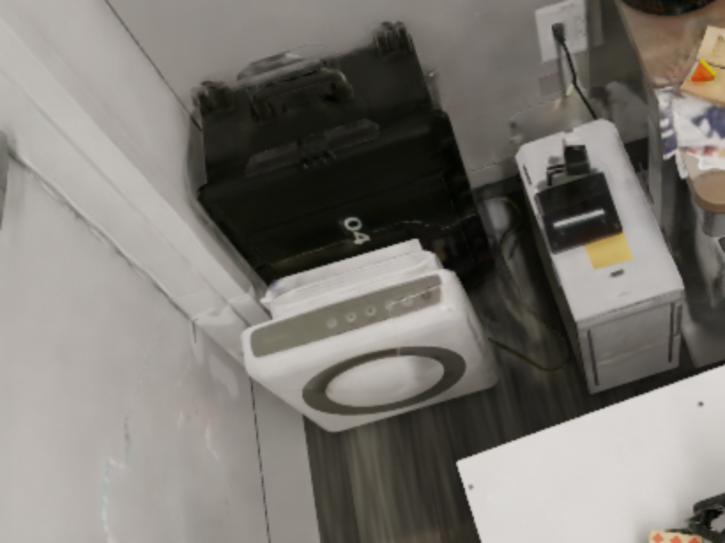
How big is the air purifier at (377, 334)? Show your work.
Actual size ≈ 43.7 cm
Opposite edges: (247, 372), (471, 307)
Size in pixels = √((471 − 247)² + (372 − 307)²) = 233 px
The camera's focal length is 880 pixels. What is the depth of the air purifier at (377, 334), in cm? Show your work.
Depth = focal length × actual size ÷ size in pixels = 880 × 43.7 ÷ 233 = 165.0 cm
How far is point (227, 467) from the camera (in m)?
1.813
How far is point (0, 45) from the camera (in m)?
1.154
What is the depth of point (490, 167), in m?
2.146
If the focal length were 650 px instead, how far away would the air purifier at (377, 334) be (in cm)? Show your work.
Depth = focal length × actual size ÷ size in pixels = 650 × 43.7 ÷ 233 = 121.9 cm
